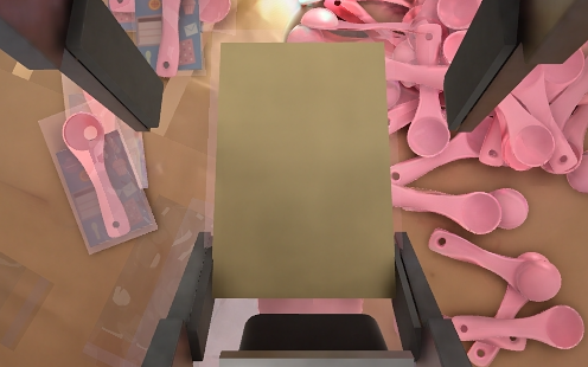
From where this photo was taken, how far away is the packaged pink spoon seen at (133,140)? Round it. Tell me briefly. 16 in from the camera.
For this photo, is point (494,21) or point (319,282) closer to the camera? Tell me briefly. The nearer one is point (494,21).
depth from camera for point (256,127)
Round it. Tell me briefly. 6 in or so.
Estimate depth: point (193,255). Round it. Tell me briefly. Roughly 6 in from the viewpoint.
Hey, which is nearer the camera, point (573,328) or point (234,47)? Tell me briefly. That's point (234,47).
